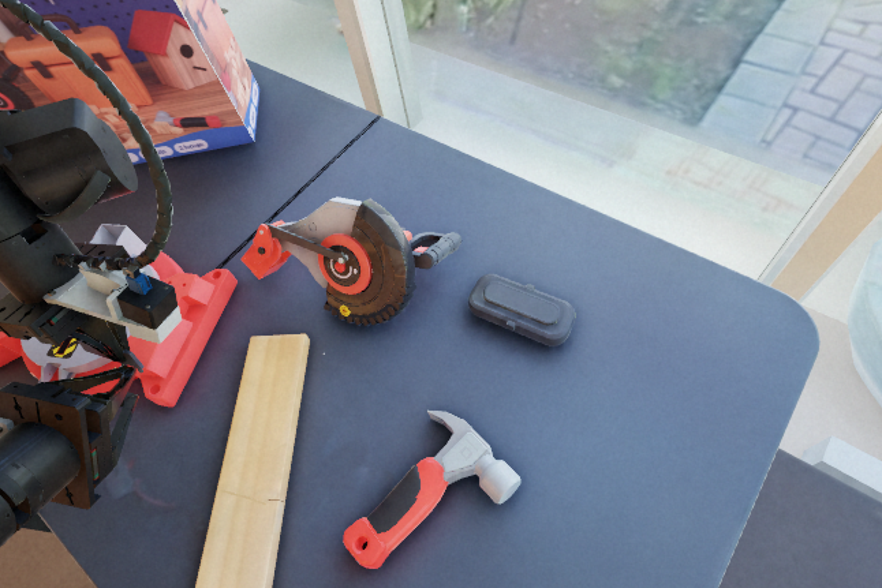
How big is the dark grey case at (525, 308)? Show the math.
Real span ≈ 11.1 cm
Opposite edges: (473, 287), (571, 328)
Span in pixels = √((571 - 473)² + (328 - 287)²) = 106 px
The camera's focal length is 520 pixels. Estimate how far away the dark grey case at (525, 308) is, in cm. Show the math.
Depth = focal length × real span / span in pixels = 520 × 11.1 / 106 = 54.5 cm
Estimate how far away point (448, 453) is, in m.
0.465
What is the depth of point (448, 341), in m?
0.552
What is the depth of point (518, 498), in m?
0.462
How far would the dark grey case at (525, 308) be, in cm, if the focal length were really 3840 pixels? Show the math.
Depth = focal length × real span / span in pixels = 3840 × 11.1 / 106 = 402.1 cm
